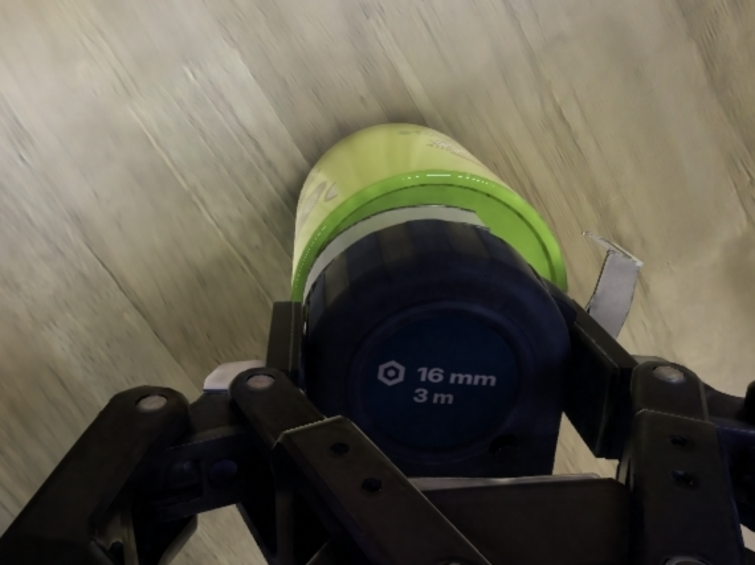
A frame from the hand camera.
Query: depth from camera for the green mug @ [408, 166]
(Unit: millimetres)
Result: About 193 mm.
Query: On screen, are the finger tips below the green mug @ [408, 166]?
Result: Yes.
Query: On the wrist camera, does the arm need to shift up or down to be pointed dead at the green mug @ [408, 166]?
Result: In the picture, up.
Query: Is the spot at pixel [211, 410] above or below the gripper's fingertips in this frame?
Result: In the frame, the spot at pixel [211, 410] is below the gripper's fingertips.
